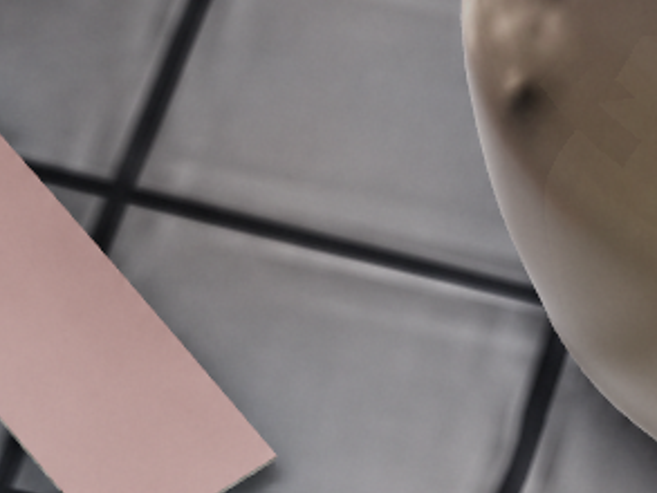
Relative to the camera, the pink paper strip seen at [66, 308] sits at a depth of seventeen inches.
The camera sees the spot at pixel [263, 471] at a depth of seventeen inches.
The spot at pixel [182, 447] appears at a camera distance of sixteen inches.
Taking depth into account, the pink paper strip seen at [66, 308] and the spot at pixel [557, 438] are two inches apart.
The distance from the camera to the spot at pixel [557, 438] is seventeen inches.
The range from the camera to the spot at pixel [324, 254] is seventeen inches.
